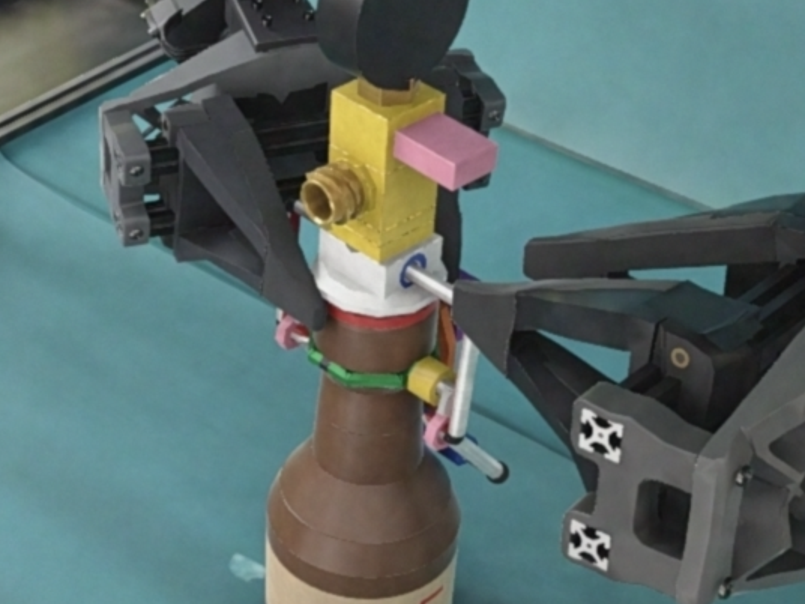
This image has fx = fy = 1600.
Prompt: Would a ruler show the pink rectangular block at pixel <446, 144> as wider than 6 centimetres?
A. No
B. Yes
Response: A.

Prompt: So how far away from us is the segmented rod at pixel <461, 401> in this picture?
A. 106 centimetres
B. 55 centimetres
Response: B.

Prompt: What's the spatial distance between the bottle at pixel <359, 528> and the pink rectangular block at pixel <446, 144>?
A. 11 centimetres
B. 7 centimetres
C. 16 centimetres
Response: C.

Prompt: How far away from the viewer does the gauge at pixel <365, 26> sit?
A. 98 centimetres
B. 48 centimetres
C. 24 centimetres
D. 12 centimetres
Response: B.

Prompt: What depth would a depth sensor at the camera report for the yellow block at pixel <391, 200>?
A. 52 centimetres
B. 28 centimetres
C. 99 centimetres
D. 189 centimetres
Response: A.

